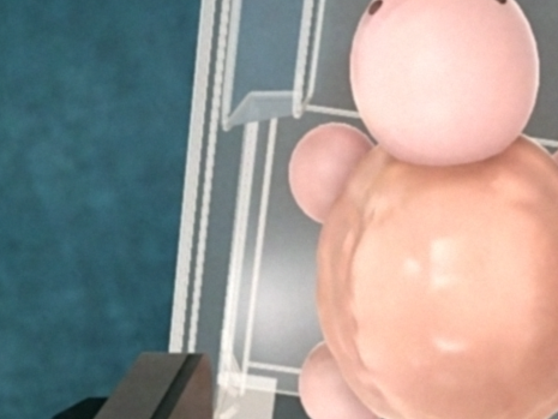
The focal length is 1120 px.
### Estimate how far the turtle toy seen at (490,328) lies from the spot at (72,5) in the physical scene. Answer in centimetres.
9.6 cm

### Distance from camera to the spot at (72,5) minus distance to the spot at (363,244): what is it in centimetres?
3.2 cm

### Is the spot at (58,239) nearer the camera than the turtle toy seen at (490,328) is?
no

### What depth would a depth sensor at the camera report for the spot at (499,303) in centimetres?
16.5 cm

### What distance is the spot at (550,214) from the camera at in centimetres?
16.9 cm

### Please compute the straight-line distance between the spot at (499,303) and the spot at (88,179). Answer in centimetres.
8.8 cm

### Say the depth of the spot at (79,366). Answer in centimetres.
23.2 cm

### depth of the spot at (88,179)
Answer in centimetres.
21.7 cm

